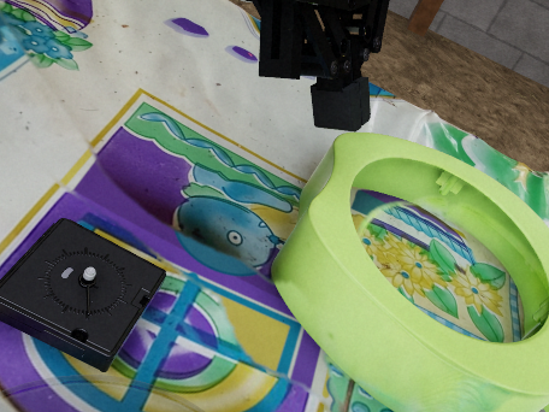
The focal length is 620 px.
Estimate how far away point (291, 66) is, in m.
0.207
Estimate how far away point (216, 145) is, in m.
0.345
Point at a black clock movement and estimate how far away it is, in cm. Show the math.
Location: (55, 292)
Opposite edges: (17, 261), (137, 325)
Apparent size = sqrt((137 - 17)^2 + (325 - 261)^2) = 136 px
Physical size: about 4.8 cm
Distance from the camera = focal length * physical size / apparent size = 620 * 4.8 / 136 = 21.9 cm
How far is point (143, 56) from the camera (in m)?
0.359
